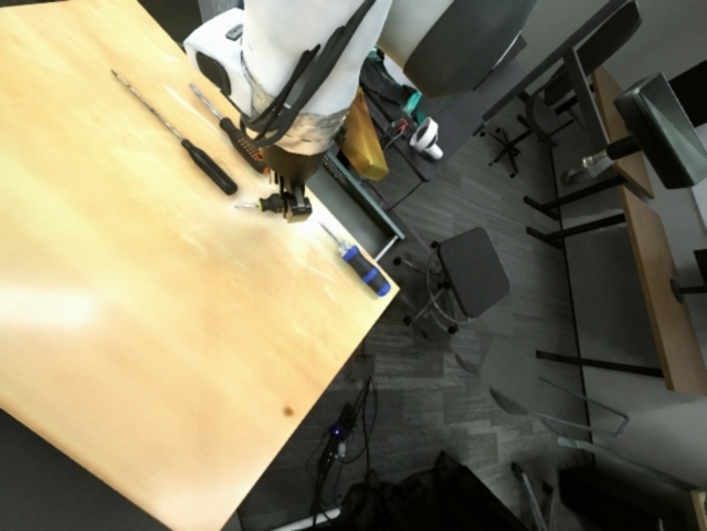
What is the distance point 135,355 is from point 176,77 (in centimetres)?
44.6

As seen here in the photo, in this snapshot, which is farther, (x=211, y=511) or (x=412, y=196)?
(x=412, y=196)

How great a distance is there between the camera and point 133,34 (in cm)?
34.6

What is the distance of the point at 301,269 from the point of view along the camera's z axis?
37.5cm

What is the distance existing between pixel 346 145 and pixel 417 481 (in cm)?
177.7

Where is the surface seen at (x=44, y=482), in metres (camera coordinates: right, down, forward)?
(-0.576, 0.405, 0.391)

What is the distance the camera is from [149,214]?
0.999 ft

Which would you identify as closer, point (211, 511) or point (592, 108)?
point (211, 511)

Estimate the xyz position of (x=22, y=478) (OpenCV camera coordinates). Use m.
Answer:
(-0.582, 0.374, 0.368)

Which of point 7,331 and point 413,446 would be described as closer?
point 7,331

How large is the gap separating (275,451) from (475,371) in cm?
179.1

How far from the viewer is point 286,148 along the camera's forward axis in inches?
7.66

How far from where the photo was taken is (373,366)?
131.1cm

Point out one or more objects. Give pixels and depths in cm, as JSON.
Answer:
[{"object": "hand controller", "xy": [426, 141], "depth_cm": 60.7}, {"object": "power strip", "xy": [347, 417], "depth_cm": 113.8}, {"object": "orange black dotted screwdriver", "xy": [233, 134], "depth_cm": 35.0}]

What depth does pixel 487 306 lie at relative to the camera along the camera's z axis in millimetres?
1109

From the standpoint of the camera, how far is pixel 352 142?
22.8 cm

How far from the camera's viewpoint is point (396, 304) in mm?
1467

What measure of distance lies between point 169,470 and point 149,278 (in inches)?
9.61
